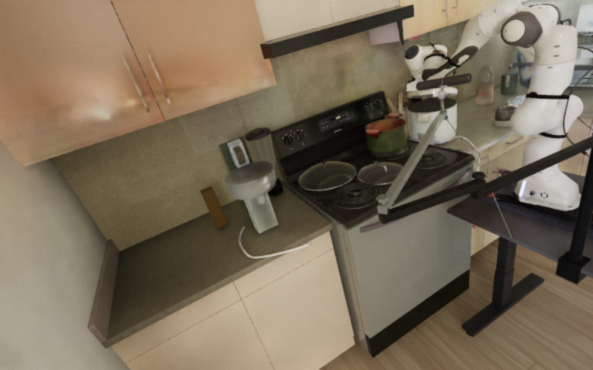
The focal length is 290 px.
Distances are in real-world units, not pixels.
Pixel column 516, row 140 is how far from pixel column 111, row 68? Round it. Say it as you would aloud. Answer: two hundred four centimetres
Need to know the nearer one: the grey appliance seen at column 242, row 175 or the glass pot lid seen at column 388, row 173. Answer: the grey appliance
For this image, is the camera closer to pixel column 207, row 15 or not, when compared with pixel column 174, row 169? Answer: yes
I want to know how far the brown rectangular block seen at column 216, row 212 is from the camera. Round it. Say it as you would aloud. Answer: one hundred forty-five centimetres
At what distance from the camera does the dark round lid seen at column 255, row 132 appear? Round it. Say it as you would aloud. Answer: one hundred forty-six centimetres
